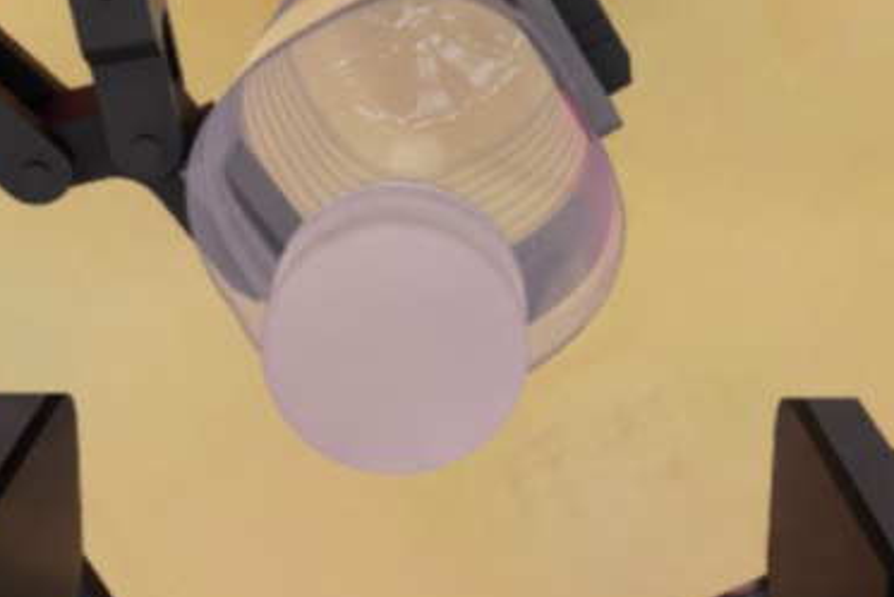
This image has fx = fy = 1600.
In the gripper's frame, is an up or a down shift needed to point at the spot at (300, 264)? up
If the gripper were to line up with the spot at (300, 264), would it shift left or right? left
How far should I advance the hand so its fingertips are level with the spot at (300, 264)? 3 cm
